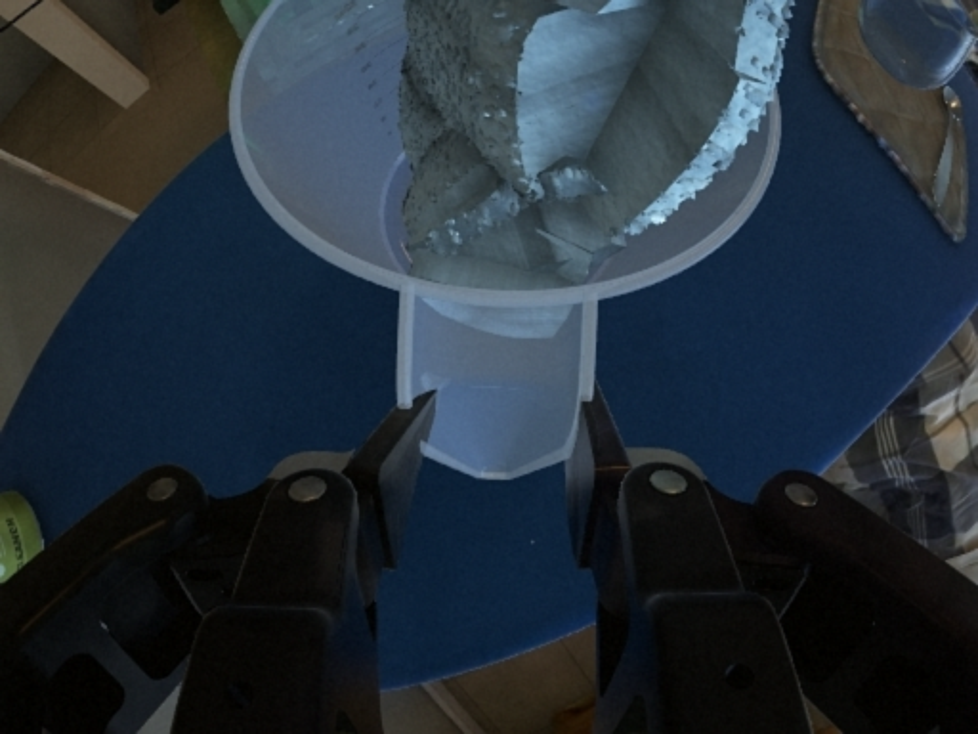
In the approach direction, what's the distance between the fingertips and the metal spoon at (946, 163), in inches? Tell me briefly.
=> Around 6.4 inches forward.
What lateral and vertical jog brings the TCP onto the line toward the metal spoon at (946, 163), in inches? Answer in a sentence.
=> It needs 14.8 inches to the right and 4.8 inches up.
